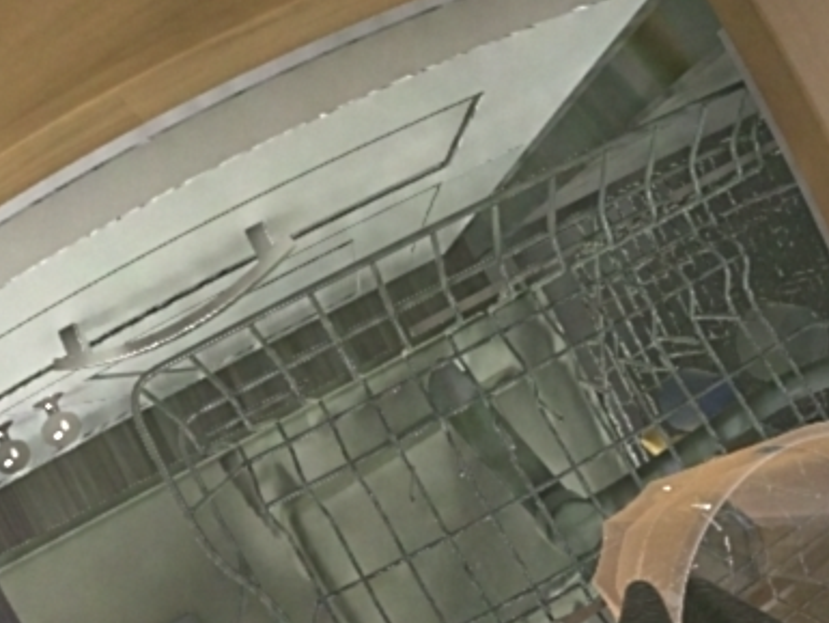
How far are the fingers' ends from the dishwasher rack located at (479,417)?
13.7 in
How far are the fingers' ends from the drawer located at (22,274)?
8.3 in
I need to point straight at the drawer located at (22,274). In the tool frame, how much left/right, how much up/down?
left by 7.6 in; up by 3.1 in
